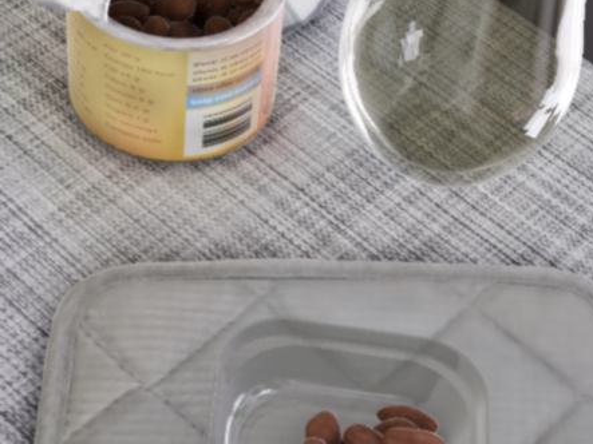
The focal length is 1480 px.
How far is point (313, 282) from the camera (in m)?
0.533
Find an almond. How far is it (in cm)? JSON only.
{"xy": [177, 7], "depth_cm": 57.4}
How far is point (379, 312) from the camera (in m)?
0.525
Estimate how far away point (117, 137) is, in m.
0.571
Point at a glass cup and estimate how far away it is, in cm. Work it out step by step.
Pixel: (437, 76)
Endpoints: (339, 59), (582, 59)
Size in the image = 582 - 339 = 243 px
Real size ≈ 8.9 cm
Distance = focal length × real size / size in the image = 1480 × 8.9 / 243 = 54.2 cm
